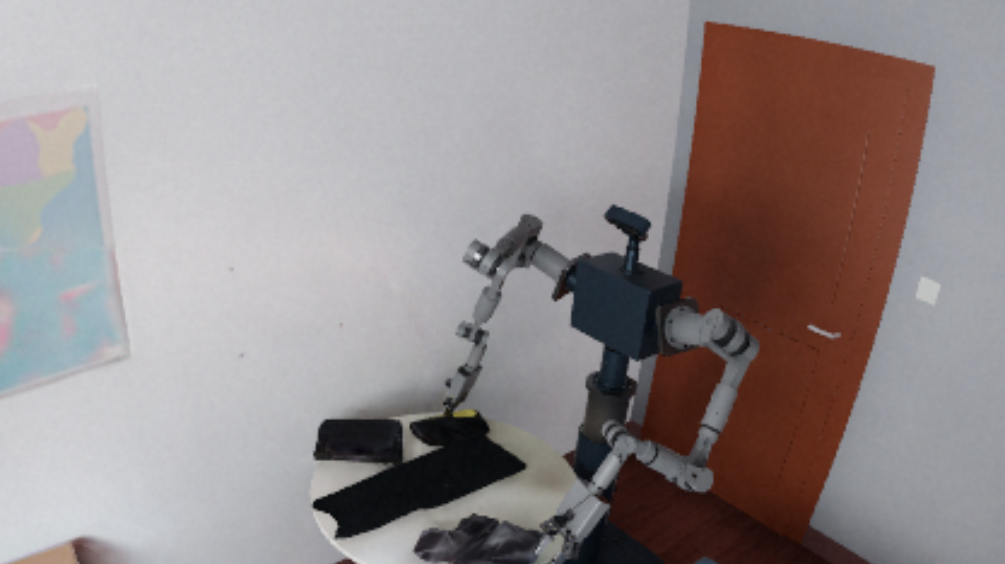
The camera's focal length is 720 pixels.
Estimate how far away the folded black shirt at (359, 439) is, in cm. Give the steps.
True size: about 25.8 cm
Endpoints: (318, 439), (402, 439)
Size in pixels = 402 - 318 = 84 px
Depth = focal length * true size / size in pixels = 720 * 25.8 / 84 = 221.1 cm
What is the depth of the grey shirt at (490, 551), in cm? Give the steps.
True size: about 30.7 cm
Endpoints: (422, 534), (534, 562)
Size in pixels = sqrt((534 - 422)^2 + (562 - 534)^2) = 115 px
Depth = focal length * true size / size in pixels = 720 * 30.7 / 115 = 192.2 cm
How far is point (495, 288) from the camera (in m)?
1.959
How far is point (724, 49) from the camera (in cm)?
258.4
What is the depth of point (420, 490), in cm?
206.7
